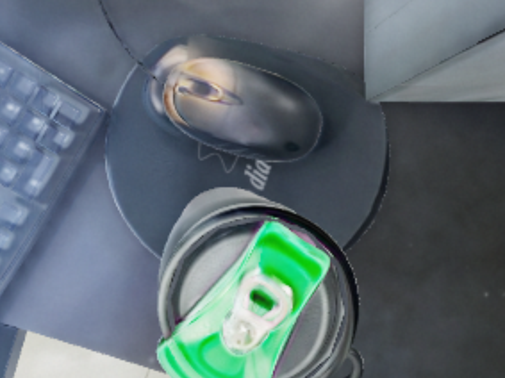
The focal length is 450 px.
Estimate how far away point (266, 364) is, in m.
0.140
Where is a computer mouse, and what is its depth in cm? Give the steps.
Pixel: (248, 120)
Edges: (164, 86), (319, 132)
Size in the image = sqrt((319 - 164)^2 + (132 - 86)^2) = 162 px
Physical size ≈ 11.1 cm
Depth = focal length * physical size / size in the image = 450 * 11.1 / 162 = 30.8 cm
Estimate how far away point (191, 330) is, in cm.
14.2
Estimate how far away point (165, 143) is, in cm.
32.8
